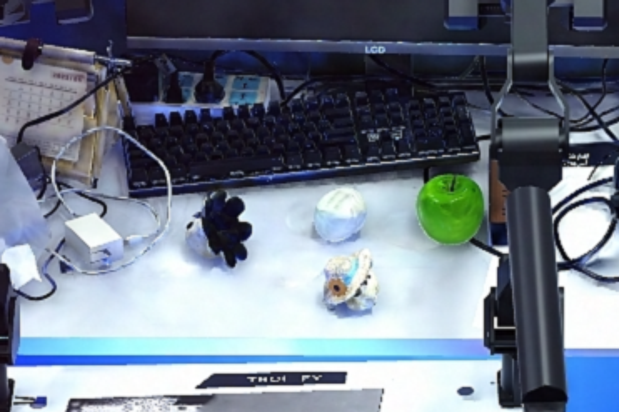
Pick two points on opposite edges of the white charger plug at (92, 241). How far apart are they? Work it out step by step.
Physical span ≈ 5.1 cm
Edge pixels: (79, 255), (109, 225)
Span in pixels = √((109 - 79)² + (255 - 225)²) = 42 px
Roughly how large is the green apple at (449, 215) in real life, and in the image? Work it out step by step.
Physical span ≈ 8.4 cm
Edge pixels: (449, 175), (449, 245)
Span in pixels = 245 - 175 = 70 px
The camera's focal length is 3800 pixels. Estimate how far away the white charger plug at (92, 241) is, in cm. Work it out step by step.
Distance = focal length · physical span / span in pixels = 3800 · 5.1 / 42 = 461.4 cm
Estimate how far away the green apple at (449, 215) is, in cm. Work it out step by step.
Distance = focal length · physical span / span in pixels = 3800 · 8.4 / 70 = 456.0 cm
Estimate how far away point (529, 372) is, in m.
3.429
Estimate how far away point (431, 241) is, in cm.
453.6
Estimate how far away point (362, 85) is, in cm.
483.0
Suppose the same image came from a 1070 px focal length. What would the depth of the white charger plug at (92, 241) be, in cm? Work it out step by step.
Distance = focal length · physical span / span in pixels = 1070 · 5.1 / 42 = 129.9 cm
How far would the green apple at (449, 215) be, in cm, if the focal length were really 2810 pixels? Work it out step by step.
Distance = focal length · physical span / span in pixels = 2810 · 8.4 / 70 = 337.2 cm
